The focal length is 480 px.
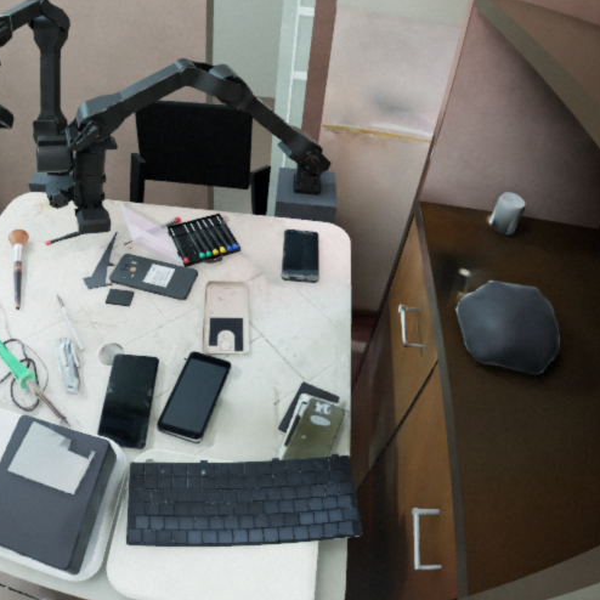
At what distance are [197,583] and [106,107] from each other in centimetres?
72.5

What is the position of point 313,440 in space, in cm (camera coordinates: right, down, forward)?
(2.1, 20.6, 68.8)

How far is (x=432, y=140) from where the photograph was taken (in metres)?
0.727

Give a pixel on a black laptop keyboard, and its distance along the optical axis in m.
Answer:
(214, 513), 0.572 m

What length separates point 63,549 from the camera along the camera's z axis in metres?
0.473

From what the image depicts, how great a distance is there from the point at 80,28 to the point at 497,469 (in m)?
1.498

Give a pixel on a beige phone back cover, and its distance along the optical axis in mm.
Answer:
(230, 320), 835 mm

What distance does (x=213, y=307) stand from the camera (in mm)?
848

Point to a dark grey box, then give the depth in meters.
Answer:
[52,474], 0.530 meters

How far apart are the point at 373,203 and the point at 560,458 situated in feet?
3.077

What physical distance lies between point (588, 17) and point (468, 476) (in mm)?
637

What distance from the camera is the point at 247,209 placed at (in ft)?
6.962

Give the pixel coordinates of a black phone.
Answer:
[182, 406]

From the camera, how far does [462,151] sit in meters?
0.719

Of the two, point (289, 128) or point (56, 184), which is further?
point (289, 128)

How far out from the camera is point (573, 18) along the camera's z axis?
510 millimetres

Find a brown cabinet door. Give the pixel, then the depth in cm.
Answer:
(396, 358), 84.9 cm

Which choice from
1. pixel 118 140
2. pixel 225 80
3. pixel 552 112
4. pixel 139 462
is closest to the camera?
pixel 139 462

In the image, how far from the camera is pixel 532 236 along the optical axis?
30.41 inches

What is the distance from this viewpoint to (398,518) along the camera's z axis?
68.4 cm

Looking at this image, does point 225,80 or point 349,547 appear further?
point 349,547

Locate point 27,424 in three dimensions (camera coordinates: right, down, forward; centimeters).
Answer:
(-36.6, 17.7, 56.9)

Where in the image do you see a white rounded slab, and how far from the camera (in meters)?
(156, 572), 0.514 meters
